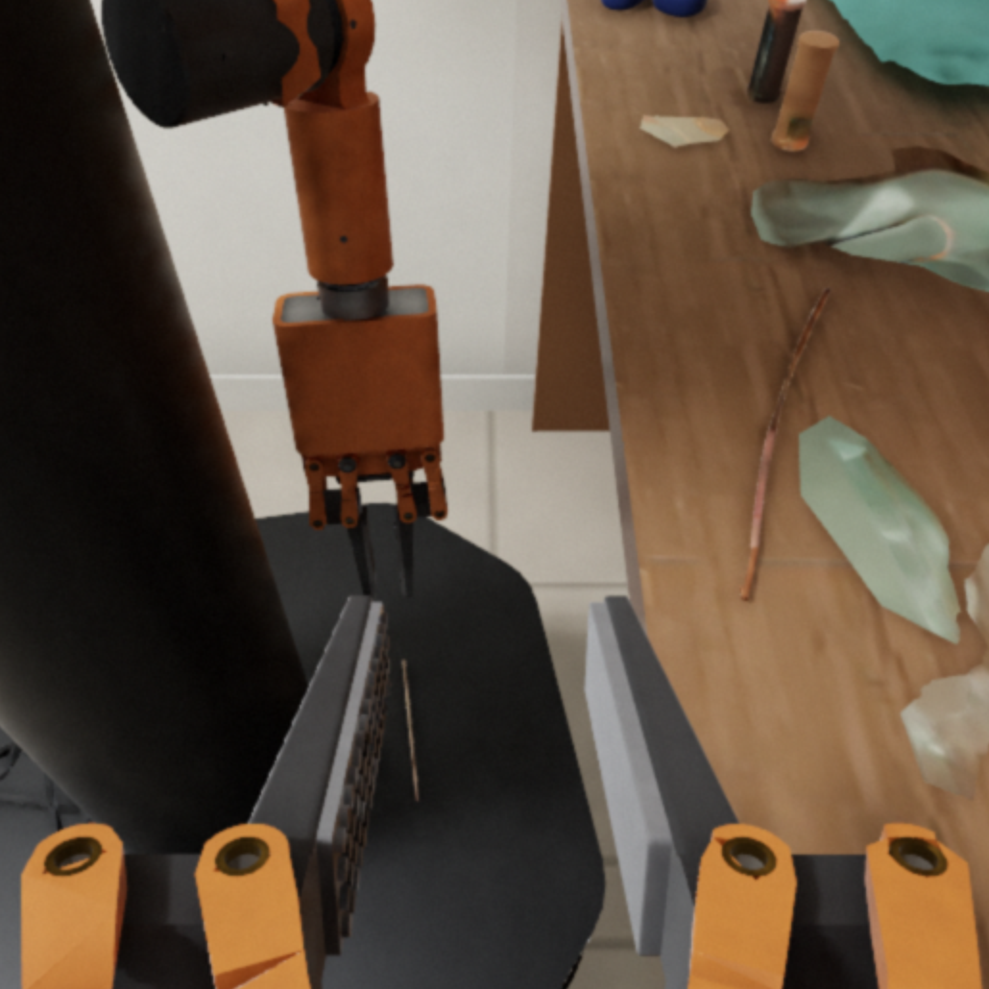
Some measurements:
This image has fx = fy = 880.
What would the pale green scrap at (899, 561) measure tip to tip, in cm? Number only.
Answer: 10.1
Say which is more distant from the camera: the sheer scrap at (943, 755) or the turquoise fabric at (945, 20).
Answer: turquoise fabric
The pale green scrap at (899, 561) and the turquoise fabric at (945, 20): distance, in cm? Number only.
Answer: 44.3
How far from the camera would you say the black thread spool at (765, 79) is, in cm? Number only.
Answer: 53.3
